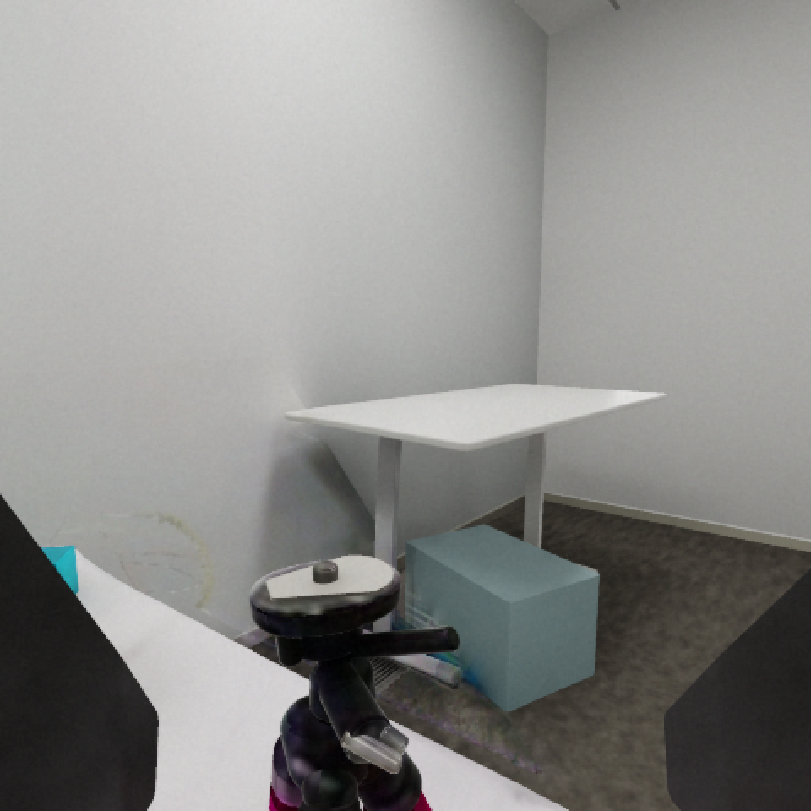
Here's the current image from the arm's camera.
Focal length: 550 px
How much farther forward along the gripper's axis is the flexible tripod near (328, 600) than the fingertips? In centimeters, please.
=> about 3.4 cm
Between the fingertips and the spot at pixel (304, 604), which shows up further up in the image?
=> the spot at pixel (304, 604)
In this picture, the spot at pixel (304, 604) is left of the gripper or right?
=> left
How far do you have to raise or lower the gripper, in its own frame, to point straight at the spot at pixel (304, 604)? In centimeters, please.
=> 1.3 cm up
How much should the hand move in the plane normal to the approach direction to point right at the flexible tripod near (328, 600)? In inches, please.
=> 0.6 in left and 0.5 in up
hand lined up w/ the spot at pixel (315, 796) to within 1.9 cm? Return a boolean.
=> false
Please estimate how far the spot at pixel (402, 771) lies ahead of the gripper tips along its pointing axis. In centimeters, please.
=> about 5.7 cm
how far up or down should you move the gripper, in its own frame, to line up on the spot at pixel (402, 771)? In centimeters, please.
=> 3.2 cm down
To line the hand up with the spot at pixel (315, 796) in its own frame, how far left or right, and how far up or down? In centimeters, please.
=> 1.8 cm left and 3.0 cm down
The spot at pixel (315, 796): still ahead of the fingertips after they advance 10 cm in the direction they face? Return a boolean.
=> false
